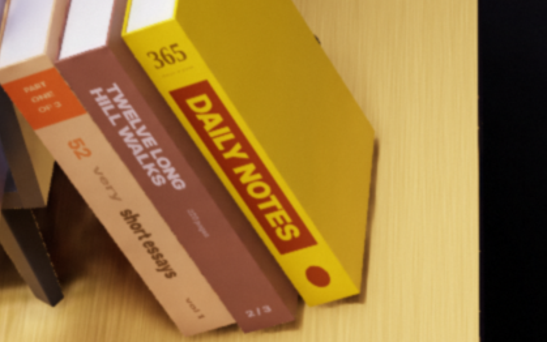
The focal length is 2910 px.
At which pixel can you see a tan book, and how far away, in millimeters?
(153, 255), 1907 millimeters

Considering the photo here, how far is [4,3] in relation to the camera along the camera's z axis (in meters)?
1.85

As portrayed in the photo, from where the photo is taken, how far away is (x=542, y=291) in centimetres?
268.8

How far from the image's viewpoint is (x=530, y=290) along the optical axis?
8.815 ft

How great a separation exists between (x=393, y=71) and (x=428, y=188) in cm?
13.0

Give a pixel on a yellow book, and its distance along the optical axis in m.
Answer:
(208,28), 1.834 m

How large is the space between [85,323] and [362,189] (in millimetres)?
211

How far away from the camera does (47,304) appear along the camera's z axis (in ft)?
6.59

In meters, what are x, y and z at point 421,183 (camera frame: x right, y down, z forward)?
(0.103, 0.009, 2.028)

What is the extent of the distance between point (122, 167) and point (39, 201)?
0.277 feet

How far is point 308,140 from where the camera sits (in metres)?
1.94

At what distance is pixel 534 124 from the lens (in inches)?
100.16

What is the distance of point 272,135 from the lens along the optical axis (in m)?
1.88

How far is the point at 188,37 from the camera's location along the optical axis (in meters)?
1.80

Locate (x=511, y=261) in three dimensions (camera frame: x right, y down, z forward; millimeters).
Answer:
(217, 83, 2661)

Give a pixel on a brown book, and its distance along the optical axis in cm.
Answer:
[248,263], 190.4 cm
